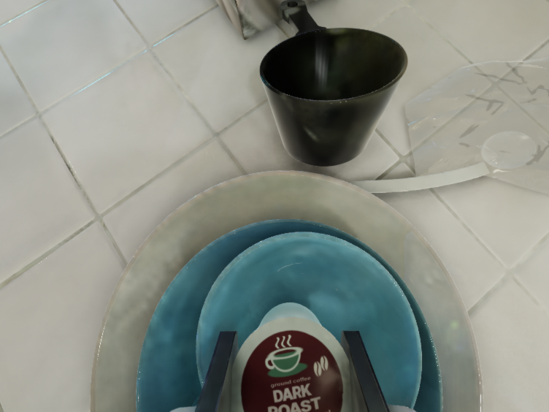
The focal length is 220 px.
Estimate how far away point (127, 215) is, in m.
0.174
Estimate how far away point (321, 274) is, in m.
0.146
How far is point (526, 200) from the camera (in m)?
0.174
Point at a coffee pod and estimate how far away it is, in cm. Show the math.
Pixel: (291, 354)
Endpoints: (232, 379), (350, 379)
Size in pixels = 350 - 232 = 118 px
Physical size ≈ 4.7 cm
Depth = focal length * physical size / size in pixels = 220 * 4.7 / 118 = 8.8 cm
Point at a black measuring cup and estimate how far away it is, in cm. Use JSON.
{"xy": [353, 79], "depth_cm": 16.3}
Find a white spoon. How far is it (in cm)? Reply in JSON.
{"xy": [464, 176], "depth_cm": 16.5}
